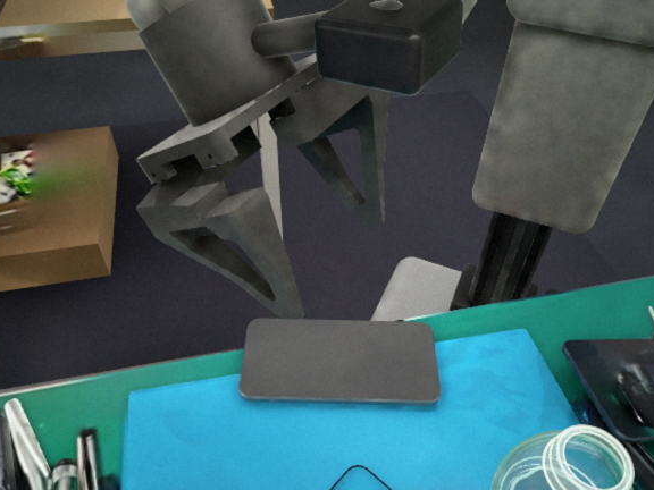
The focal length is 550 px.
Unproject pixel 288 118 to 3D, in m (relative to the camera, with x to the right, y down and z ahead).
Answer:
(-0.017, -0.056, 0.247)

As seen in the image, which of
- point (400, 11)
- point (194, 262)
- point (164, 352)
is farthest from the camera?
point (194, 262)

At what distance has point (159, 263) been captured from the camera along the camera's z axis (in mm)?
1586

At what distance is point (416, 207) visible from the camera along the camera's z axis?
5.829 feet

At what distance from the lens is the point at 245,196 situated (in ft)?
0.736

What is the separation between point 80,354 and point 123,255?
33.8 cm

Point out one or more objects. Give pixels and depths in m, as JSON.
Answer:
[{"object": "dark grey phone", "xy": [380, 349], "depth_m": 0.435}]

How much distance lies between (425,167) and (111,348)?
115.9cm

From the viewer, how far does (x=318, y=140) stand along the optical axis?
1.070 feet

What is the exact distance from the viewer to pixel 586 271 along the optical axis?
158.5 cm

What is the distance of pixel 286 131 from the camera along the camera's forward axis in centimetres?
25.2

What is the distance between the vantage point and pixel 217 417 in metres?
0.402

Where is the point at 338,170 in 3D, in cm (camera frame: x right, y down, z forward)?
(0.7, -4.4, 32.6)

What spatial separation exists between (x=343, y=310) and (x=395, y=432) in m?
1.080

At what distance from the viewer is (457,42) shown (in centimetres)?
20.7

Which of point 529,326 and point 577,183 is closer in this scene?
point 529,326

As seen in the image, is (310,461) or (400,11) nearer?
(400,11)

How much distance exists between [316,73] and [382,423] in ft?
0.844
